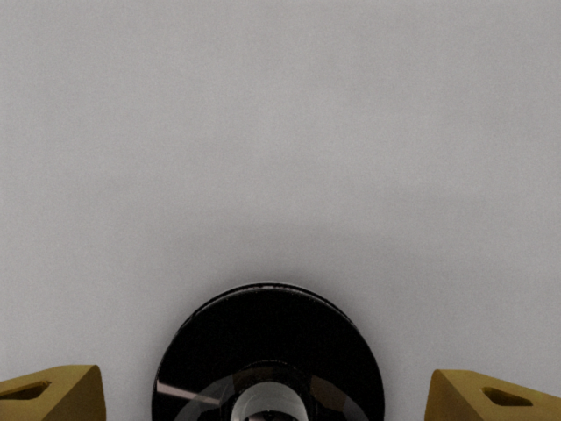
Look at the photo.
**How far off is the surface at [457, 308] from the hand's fingertips? A rough figure will do.**
Estimated at 3 inches.

**Operator here: in the gripper camera, should I jog up or down to aim at the surface at [507, 109]?**
Go up.

**Would a 2 inches advance of the TCP along its approach vector fall short of the surface at [507, 109]? (yes/no)**
yes

**In gripper-forward terms, how far away is the surface at [136, 347] from the tips? A rough figure will do.**
Close to 2 inches.

